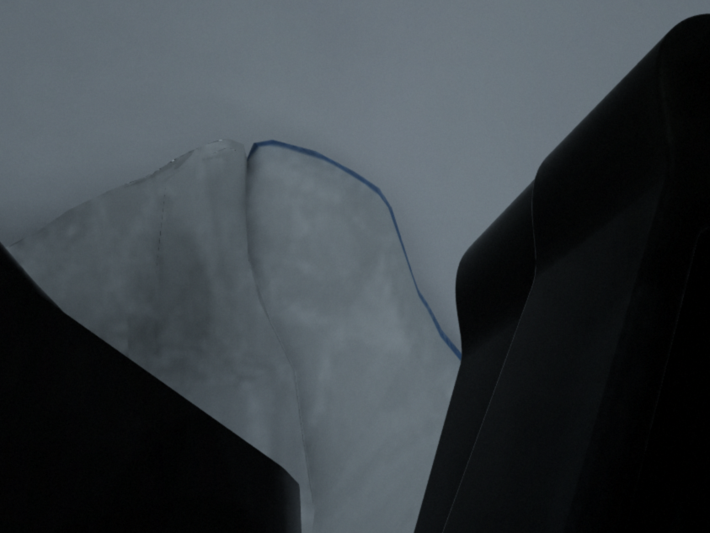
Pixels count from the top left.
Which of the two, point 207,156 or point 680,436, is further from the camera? point 207,156
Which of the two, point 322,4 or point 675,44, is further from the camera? point 322,4
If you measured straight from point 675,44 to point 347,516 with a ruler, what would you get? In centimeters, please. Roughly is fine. around 21cm
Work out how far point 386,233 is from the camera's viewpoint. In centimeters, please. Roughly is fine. around 30cm
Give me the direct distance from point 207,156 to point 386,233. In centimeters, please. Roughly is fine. around 7cm
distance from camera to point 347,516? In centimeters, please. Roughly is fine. around 26cm
